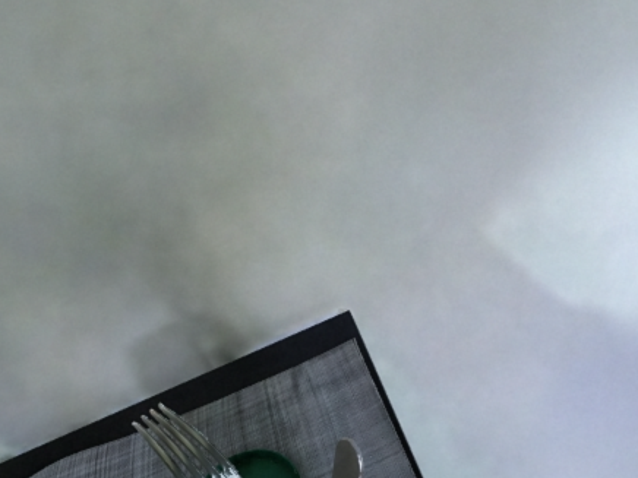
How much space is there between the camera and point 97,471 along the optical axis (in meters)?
0.465

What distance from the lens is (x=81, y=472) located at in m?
0.467

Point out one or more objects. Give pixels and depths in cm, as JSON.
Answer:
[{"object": "utensil", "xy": [347, 469], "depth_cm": 21.6}]

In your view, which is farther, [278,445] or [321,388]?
[321,388]

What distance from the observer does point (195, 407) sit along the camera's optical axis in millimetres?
493

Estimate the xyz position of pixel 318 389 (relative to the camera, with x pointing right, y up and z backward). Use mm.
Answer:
(-4, -119, -457)

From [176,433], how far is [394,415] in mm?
209

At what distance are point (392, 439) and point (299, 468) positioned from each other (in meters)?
0.066

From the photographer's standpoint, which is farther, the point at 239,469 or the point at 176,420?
the point at 239,469

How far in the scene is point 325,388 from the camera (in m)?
0.456

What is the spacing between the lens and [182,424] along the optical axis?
24.1 cm

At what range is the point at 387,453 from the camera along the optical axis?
39.3 cm

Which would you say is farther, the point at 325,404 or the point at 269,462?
the point at 325,404

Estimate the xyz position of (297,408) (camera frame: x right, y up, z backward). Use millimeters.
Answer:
(-19, -131, -450)

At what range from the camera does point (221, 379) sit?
509 millimetres

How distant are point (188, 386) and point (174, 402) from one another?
0.71 inches

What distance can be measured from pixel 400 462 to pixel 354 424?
0.044 m

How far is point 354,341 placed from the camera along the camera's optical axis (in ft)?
1.589
